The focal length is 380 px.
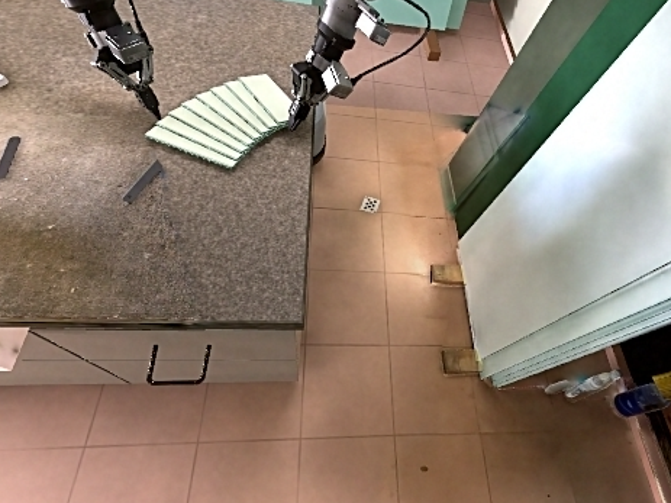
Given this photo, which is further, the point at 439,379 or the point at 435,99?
the point at 435,99

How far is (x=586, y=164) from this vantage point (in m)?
0.872

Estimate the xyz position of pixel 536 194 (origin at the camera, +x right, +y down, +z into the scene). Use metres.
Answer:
(0.597, -0.165, 1.045)

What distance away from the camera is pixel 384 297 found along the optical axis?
139.9cm

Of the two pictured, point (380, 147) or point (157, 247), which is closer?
point (157, 247)

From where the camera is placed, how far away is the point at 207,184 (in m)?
0.684

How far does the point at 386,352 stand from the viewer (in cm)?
129.2

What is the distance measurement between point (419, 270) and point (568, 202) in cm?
64.8

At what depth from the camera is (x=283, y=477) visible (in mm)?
1091

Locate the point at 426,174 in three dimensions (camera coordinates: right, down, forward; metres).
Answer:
(0.439, -0.357, 1.736)

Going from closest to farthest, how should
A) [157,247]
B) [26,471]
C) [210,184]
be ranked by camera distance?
[157,247] < [210,184] < [26,471]

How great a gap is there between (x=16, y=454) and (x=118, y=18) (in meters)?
1.136

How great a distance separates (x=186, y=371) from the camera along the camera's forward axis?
104.3 cm

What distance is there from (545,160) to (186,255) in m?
0.967

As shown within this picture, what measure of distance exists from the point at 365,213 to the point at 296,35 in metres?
0.785

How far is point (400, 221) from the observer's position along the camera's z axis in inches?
62.49

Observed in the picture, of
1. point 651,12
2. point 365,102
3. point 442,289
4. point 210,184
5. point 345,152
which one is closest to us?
point 210,184

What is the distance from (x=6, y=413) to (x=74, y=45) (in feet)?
3.266

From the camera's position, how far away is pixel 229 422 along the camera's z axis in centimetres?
116.0

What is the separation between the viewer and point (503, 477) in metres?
1.107

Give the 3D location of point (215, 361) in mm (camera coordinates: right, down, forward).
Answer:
(-286, 273, 959)

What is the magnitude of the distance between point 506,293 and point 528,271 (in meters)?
0.123

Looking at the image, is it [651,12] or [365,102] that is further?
[365,102]
